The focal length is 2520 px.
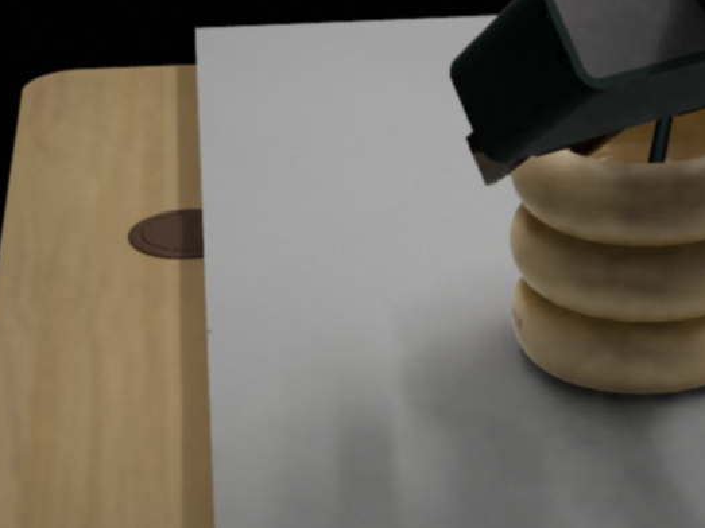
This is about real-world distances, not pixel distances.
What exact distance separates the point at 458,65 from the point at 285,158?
36.6 centimetres

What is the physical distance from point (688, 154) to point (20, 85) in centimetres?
165.2

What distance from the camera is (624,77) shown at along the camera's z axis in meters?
0.837

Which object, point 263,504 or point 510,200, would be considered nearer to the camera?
point 263,504

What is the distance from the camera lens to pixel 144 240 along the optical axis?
3.961ft

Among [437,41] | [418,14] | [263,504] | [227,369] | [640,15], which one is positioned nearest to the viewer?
[640,15]

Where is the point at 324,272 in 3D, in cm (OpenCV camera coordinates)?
(-1.3, 0.4, 112.2)

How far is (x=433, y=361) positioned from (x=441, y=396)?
0.032 metres

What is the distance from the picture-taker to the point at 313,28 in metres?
1.428

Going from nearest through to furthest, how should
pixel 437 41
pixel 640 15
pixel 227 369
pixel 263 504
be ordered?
pixel 640 15 < pixel 263 504 < pixel 227 369 < pixel 437 41

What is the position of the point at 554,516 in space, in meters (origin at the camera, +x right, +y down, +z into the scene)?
(0.074, 0.092, 0.919)

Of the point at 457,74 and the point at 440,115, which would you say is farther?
the point at 440,115

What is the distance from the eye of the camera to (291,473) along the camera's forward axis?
3.133 ft

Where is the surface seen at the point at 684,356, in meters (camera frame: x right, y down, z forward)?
(0.131, 0.036, 0.992)

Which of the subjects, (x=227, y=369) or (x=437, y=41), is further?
(x=437, y=41)

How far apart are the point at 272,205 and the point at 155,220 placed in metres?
0.068

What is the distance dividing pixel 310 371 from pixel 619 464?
5.75 inches

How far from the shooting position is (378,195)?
1.201m

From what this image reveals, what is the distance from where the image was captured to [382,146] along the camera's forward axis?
1.260m

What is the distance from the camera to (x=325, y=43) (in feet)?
4.607

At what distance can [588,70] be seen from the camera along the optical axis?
2.728 feet

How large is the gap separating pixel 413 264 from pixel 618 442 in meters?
0.188

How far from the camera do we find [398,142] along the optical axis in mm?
1265
